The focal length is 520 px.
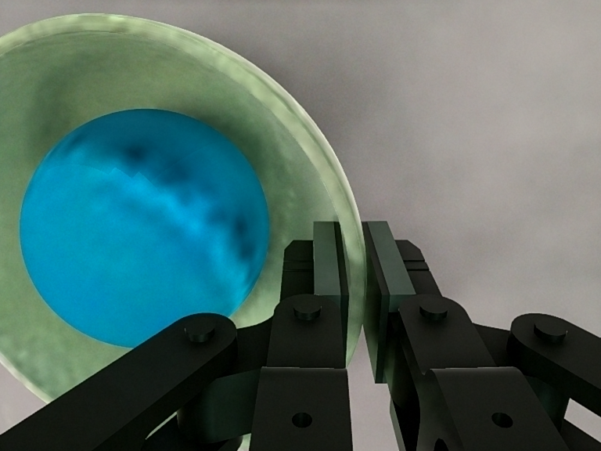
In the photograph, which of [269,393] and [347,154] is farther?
[347,154]

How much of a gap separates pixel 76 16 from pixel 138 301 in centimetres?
6.2

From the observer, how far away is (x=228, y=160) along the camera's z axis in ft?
0.424

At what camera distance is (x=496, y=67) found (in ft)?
0.461

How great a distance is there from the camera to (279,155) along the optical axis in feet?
0.490

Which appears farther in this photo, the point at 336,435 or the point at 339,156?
the point at 339,156

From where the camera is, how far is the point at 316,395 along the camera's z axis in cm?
6.8

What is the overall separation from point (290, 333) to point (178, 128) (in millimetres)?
63

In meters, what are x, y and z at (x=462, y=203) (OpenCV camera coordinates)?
(0.049, -0.007, 0.158)

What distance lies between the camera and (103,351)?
171 millimetres

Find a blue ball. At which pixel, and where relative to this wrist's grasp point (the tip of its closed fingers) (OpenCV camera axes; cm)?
[173,227], offset (-4.0, -1.0, -1.7)

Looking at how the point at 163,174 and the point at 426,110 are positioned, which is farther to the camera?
the point at 426,110

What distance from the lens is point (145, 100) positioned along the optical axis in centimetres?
15.2

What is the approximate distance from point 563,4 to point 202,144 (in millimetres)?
96

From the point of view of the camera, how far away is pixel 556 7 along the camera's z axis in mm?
131

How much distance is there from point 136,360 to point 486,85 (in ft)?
0.376

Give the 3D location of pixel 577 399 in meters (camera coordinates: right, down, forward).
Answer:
(0.042, 0.026, 0.080)

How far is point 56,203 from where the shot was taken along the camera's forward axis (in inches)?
4.54
